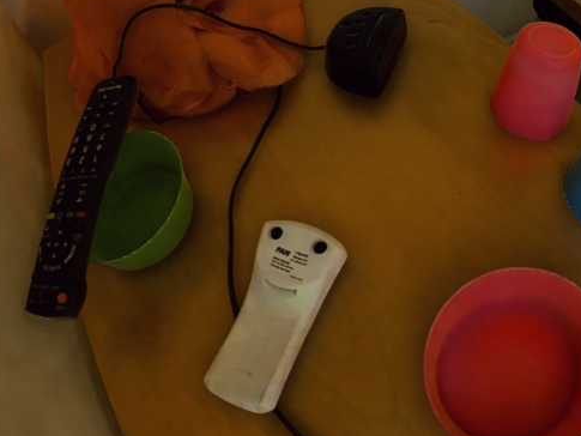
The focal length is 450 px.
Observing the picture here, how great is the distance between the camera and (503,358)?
26.4 cm

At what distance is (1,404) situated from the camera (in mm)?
223

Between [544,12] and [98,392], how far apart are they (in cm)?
72.6

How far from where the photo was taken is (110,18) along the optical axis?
365mm

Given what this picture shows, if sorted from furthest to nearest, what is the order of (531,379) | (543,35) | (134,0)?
(134,0), (543,35), (531,379)

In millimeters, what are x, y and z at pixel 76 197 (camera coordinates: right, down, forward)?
(-163, -14, 313)

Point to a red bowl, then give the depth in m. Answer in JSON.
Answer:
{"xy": [498, 362], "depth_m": 0.264}

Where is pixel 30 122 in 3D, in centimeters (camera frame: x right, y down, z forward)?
(-33.8, -11.5, 50.2)

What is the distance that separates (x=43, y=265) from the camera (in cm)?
29.3

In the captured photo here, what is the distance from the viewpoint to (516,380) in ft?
0.838

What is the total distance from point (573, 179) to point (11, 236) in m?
0.469

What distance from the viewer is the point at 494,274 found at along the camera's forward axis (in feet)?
0.823

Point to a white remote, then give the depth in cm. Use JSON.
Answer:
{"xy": [298, 282], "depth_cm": 29.0}

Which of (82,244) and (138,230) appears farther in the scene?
(138,230)

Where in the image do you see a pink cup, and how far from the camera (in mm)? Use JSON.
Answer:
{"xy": [544, 71], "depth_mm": 277}

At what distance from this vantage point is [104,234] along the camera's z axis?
15.05 inches

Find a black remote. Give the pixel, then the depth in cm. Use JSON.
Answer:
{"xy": [62, 226], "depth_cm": 30.6}

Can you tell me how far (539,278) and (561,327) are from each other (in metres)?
0.050

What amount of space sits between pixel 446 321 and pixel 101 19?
0.383 m

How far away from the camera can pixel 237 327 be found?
29.3 centimetres
